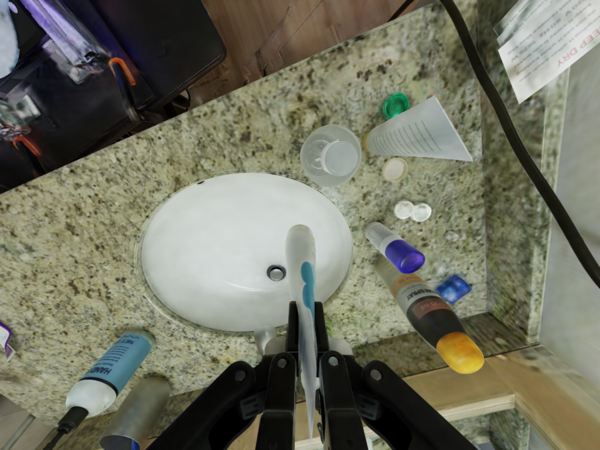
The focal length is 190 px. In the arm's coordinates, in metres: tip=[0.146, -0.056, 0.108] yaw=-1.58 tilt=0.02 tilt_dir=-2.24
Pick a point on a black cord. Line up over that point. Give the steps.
Black cord: at (574, 241)
Going straight down, the gripper lands at: (301, 235)
Offset right in the picture ≈ 0.231 m
Offset up in the picture ≈ 0.035 m (measured parallel to the ground, though from here the point appears below the landing spot)
Picture right, in the arm's axes = (cos(yaw), sin(yaw)) = (cos(-1.58), sin(-1.58)) = (-0.009, -1.000)
Picture up, in the arm's axes = (-sin(yaw), cos(yaw)) = (1.000, -0.009)
Move = offset right × picture right + offset up × picture up = 0.231 × (-0.009, -1.000) + 0.035 × (1.000, -0.009) = (0.033, -0.231) m
Goal = tip + move = (0.146, -0.056) + (0.033, -0.231) = (0.179, -0.287) m
Length of the move = √(0.033² + (-0.231)²) = 0.233 m
Lined up before the move (within 0.02 m)? 0.233 ≥ 0.02, so no
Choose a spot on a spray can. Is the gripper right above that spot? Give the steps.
Spray can: at (430, 307)
Going straight down, the gripper lands at: (301, 235)
Offset right in the picture ≈ 0.155 m
Offset up in the picture ≈ -0.069 m
Picture right, in the arm's axes = (cos(yaw), sin(yaw)) = (cos(-1.58), sin(-1.58)) = (-0.009, -1.000)
Picture up, in the arm's axes = (-sin(yaw), cos(yaw)) = (1.000, -0.009)
Move = offset right × picture right + offset up × picture up = 0.155 × (-0.009, -1.000) + (-0.069) × (1.000, -0.009) = (-0.070, -0.154) m
Goal = tip + move = (0.146, -0.056) + (-0.070, -0.154) = (0.076, -0.210) m
Length of the move = √((-0.070)² + (-0.154)²) = 0.169 m
Lined up (within 0.02 m)? 0.169 ≥ 0.02, so no
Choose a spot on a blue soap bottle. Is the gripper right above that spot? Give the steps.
Blue soap bottle: at (102, 376)
Going straight down, the gripper lands at: (301, 235)
Offset right in the picture ≈ -0.338 m
Offset up in the picture ≈ -0.251 m
Picture right, in the arm's axes = (cos(yaw), sin(yaw)) = (cos(-1.58), sin(-1.58)) = (-0.009, -1.000)
Picture up, in the arm's axes = (-sin(yaw), cos(yaw)) = (1.000, -0.009)
Move = offset right × picture right + offset up × picture up = -0.338 × (-0.009, -1.000) + (-0.251) × (1.000, -0.009) = (-0.248, 0.340) m
Goal = tip + move = (0.146, -0.056) + (-0.248, 0.340) = (-0.102, 0.284) m
Length of the move = √((-0.248)² + 0.340²) = 0.421 m
Lined up (within 0.02 m)? 0.421 ≥ 0.02, so no
